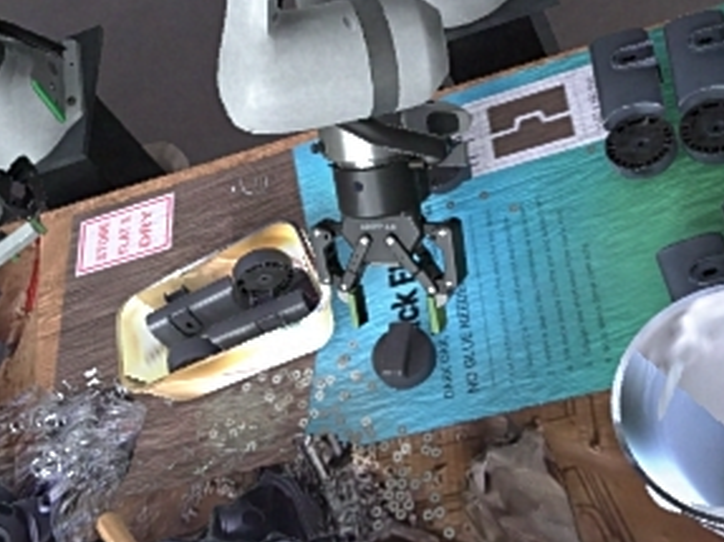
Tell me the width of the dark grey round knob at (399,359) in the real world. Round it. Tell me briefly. It measures about 6 cm.
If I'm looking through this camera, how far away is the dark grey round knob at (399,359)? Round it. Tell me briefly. About 110 cm.
